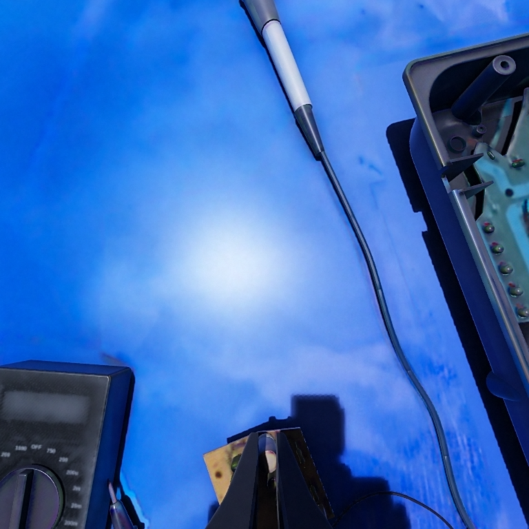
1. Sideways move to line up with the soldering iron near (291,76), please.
right by 0.016 meters
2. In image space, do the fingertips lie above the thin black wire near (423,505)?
yes
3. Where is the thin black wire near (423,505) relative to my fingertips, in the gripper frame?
right by 0.085 meters, down by 0.068 meters and forward by 0.018 meters
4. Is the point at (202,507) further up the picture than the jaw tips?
no
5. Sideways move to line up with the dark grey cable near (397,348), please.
right by 0.076 meters
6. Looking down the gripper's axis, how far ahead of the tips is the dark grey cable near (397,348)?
0.057 meters
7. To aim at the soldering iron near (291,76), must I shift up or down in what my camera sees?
up
